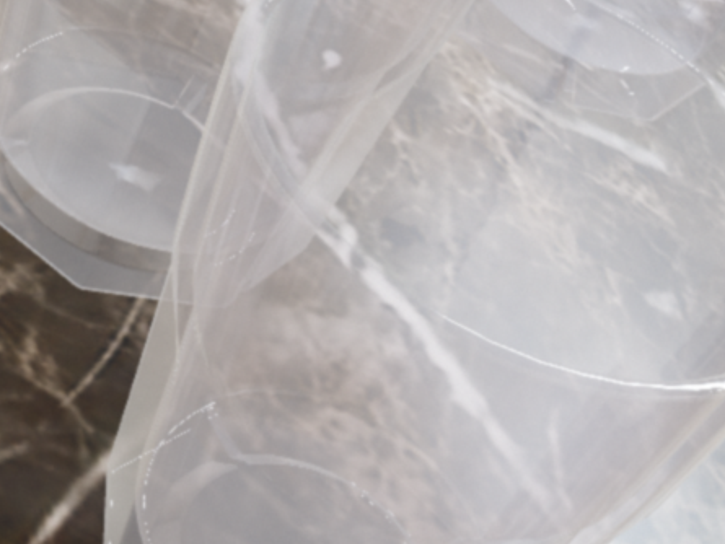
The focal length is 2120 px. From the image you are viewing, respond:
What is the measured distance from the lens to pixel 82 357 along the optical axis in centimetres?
34.4

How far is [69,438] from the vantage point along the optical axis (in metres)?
0.331

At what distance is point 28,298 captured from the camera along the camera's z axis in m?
0.349

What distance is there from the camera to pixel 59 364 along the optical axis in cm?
34.1
